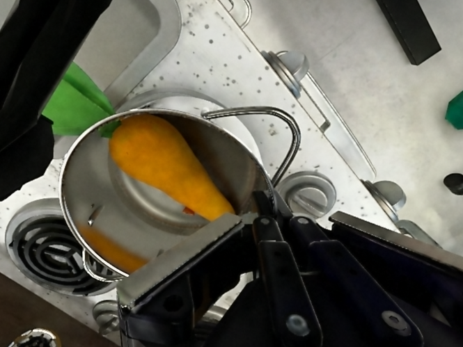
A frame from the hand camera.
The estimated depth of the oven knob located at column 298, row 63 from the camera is 22.4 cm.
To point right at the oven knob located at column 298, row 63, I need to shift 4.4 cm to the right and 9.6 cm up.
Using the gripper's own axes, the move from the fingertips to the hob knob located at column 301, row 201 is 4.1 cm to the right, 2.0 cm down and 4.1 cm forward.
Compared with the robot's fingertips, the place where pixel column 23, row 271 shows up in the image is lower.
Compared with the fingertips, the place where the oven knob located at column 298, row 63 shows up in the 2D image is higher.
